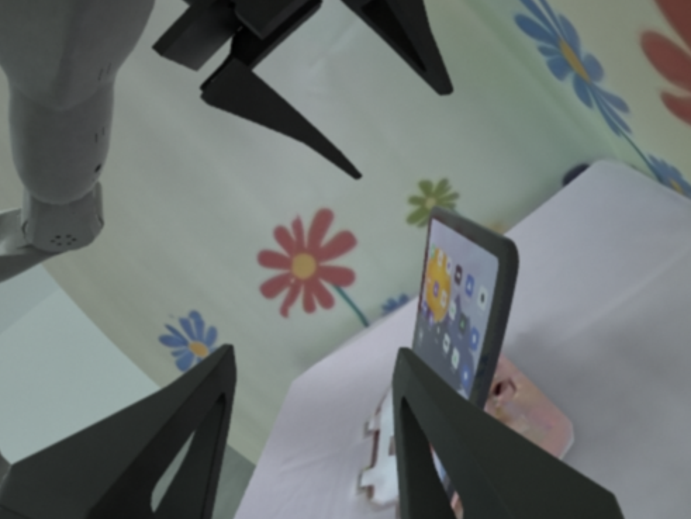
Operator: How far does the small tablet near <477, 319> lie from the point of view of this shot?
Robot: 7.4 inches
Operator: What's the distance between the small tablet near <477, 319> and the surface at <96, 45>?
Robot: 10.7 inches
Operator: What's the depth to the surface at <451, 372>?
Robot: 8.6 inches
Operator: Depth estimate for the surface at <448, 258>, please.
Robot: 9.5 inches
